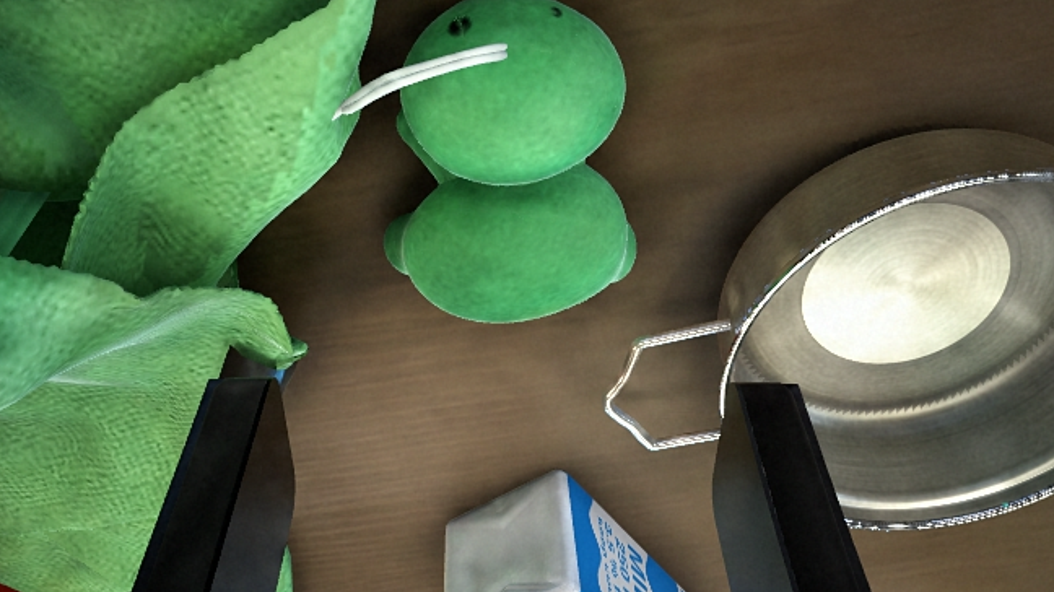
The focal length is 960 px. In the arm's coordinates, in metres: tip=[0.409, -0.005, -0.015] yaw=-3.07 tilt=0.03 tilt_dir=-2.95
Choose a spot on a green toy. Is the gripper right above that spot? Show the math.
Green toy: pixel (553, 98)
Going straight down, the gripper lands at: (492, 158)
Gap right in the image ≈ 0.011 m
Gap up in the image ≈ 0.010 m
Image right, in the arm's axes = (cos(yaw), sin(yaw)) = (cos(-3.07), sin(-3.07)) = (-0.997, -0.072)
Image up, in the arm's axes = (-sin(yaw), cos(yaw)) = (0.072, -0.997)
Move = gap right × image right + gap up × image up = 0.011 × (-0.997, -0.072) + 0.010 × (0.072, -0.997) = (-0.010, -0.011) m
Target = tip + move = (0.409, -0.005) + (-0.010, -0.011) = (0.399, -0.016) m
Distance to move = √((-0.010)² + (-0.011)²) = 0.015 m
Lined up (within 0.02 m)? 0.015 < 0.02, so yes
